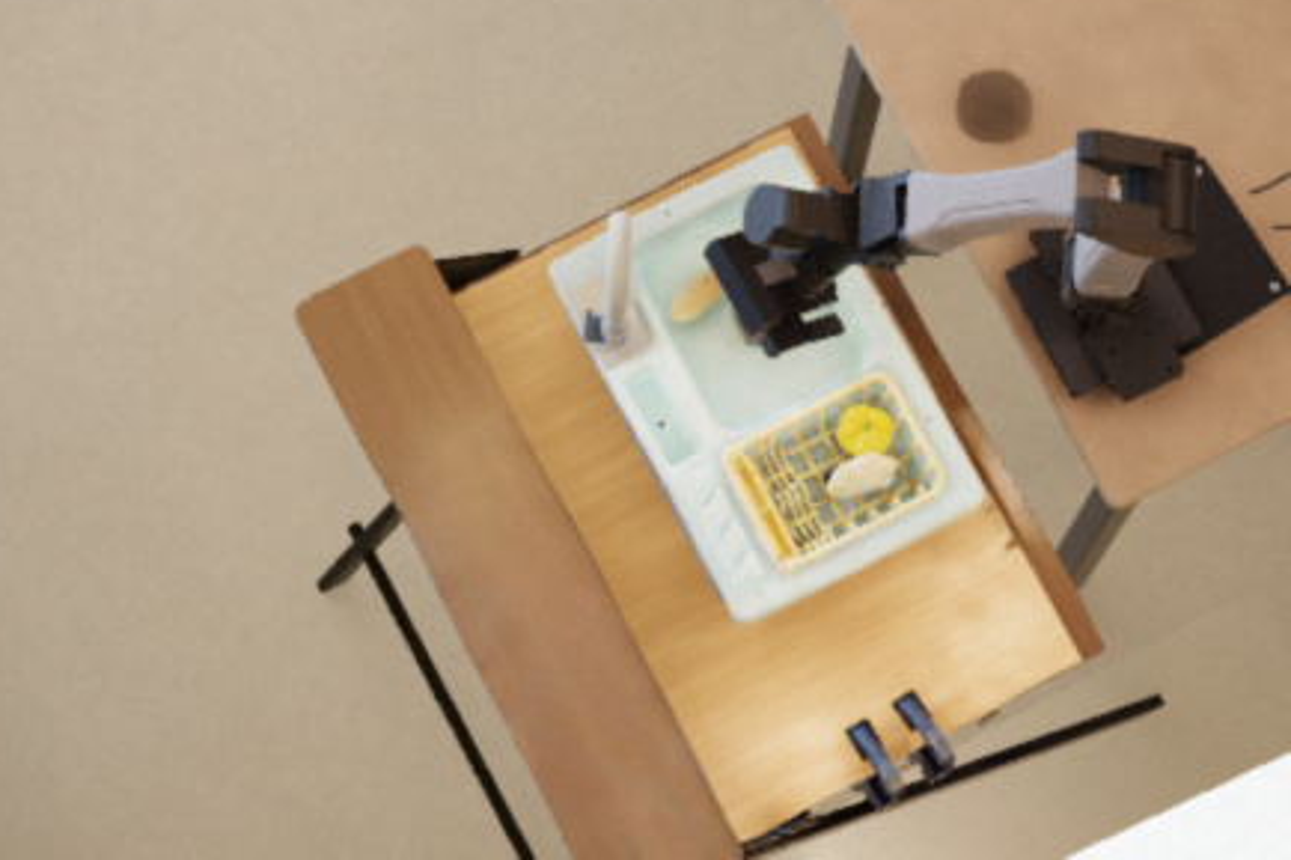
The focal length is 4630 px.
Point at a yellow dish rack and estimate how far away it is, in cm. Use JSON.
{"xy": [768, 519], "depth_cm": 434.0}
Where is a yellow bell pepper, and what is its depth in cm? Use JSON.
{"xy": [864, 432], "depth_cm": 431.6}
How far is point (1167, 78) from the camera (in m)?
4.51
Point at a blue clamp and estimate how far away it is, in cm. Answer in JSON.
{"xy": [864, 733], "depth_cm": 432.9}
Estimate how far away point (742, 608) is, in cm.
428.9
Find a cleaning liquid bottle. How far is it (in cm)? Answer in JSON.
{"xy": [867, 477], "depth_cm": 428.3}
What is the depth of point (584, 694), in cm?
426.0
